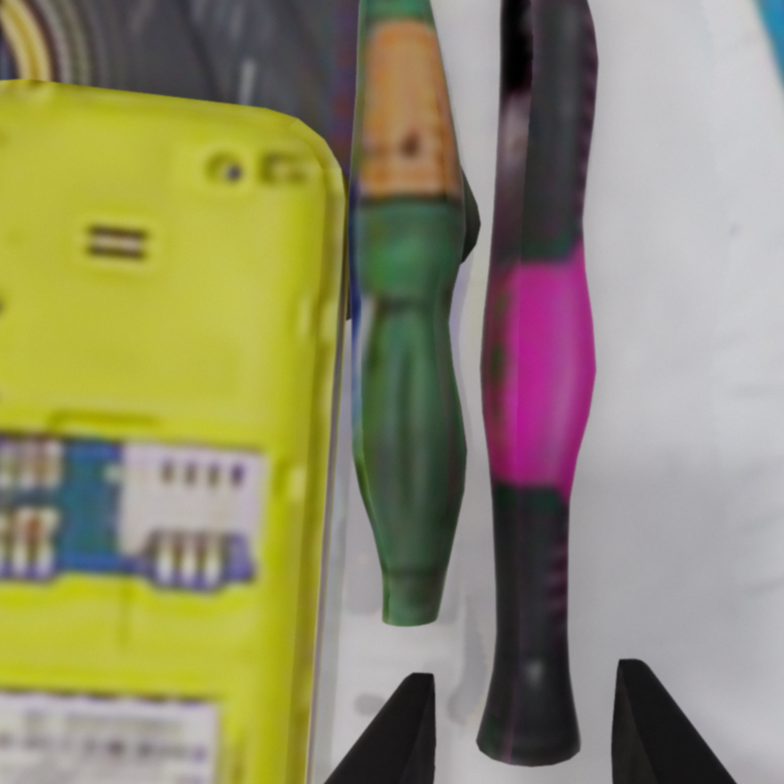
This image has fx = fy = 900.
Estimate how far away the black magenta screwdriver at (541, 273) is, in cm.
11.0
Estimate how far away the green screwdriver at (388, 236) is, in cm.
10.7
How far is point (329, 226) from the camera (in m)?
0.11
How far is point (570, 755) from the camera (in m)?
0.11
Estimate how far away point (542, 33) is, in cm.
10.7
